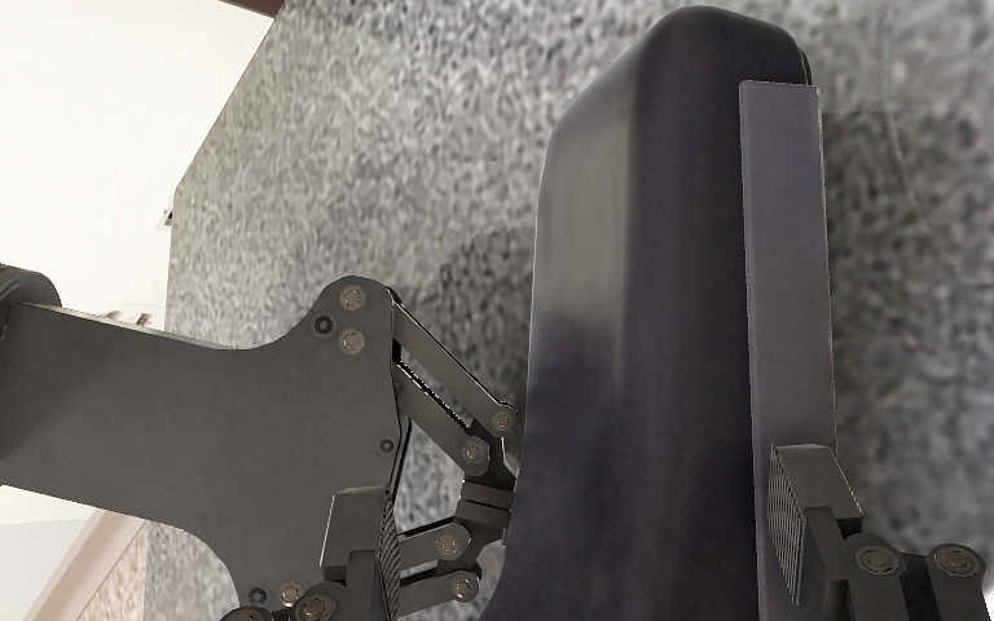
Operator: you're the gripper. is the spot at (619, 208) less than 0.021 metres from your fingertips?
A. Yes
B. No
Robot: B.
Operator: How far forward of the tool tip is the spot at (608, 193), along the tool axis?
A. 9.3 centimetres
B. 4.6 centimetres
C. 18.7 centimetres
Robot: B.
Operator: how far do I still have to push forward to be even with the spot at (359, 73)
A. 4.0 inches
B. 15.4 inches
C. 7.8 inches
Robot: C.
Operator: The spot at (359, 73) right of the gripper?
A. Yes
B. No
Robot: B.
